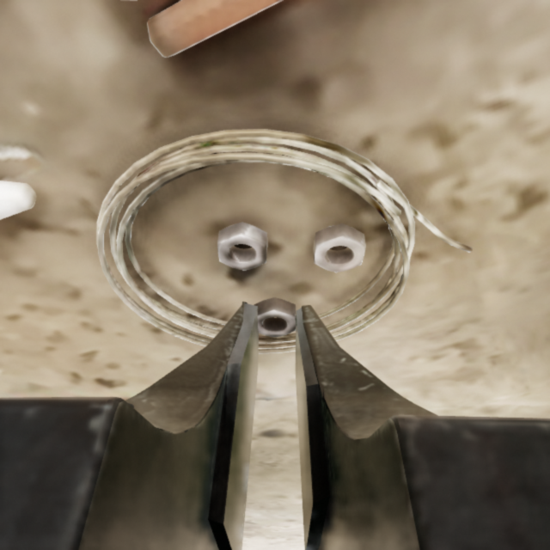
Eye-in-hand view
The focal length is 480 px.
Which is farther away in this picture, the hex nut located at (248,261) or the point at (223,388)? The hex nut located at (248,261)
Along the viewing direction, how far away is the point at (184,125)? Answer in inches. 4.3 inches
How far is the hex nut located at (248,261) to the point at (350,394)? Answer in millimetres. 64 millimetres
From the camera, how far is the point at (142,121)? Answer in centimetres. 10.9 centimetres
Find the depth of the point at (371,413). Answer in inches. 2.8 inches
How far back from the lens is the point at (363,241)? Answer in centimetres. 13.1 centimetres
